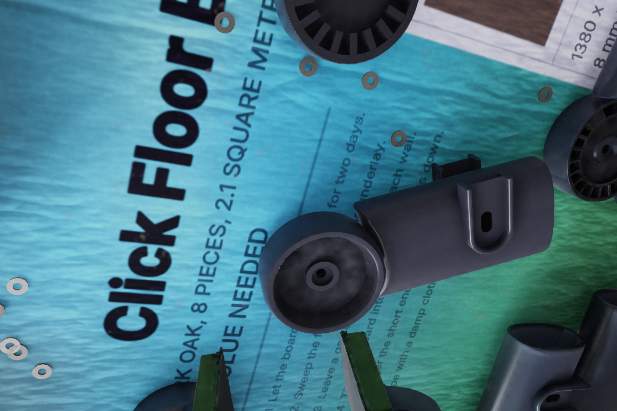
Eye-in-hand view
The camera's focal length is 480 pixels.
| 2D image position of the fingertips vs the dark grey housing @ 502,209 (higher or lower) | Lower. |
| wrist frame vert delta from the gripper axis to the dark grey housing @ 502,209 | 2.3 centimetres up. |
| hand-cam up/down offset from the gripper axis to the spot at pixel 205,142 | 6.0 centimetres up. |
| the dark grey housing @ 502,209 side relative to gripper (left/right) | Right. |
